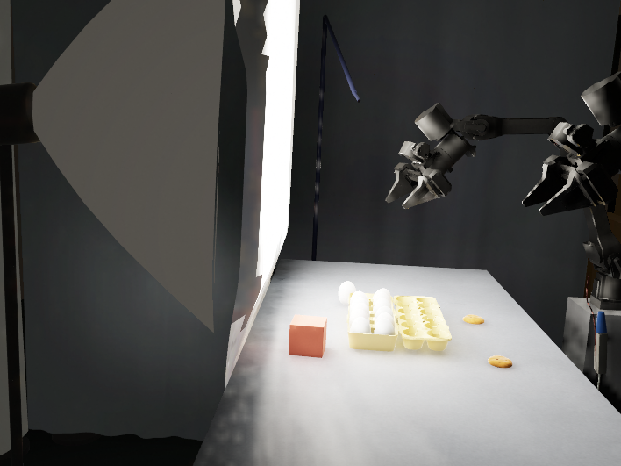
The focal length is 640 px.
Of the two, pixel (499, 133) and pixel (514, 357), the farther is pixel (499, 133).
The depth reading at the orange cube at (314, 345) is 1.13 m.
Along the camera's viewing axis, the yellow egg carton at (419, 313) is 1.29 m out.
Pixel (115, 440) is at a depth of 2.28 m.
